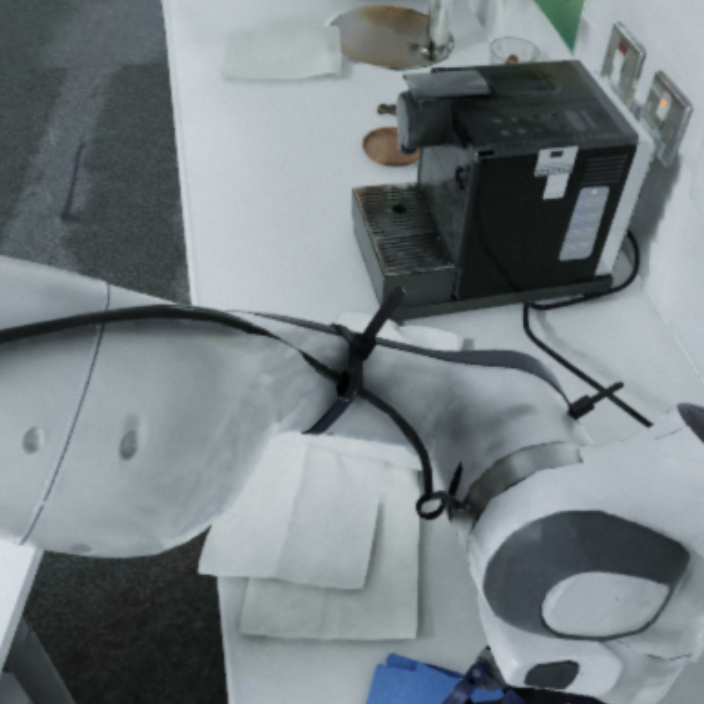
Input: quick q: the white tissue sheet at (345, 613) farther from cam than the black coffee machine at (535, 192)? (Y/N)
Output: N
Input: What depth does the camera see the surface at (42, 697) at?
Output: approx. 1055 mm
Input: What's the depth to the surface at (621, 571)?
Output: approx. 398 mm
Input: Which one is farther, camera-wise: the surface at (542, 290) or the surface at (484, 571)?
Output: the surface at (542, 290)
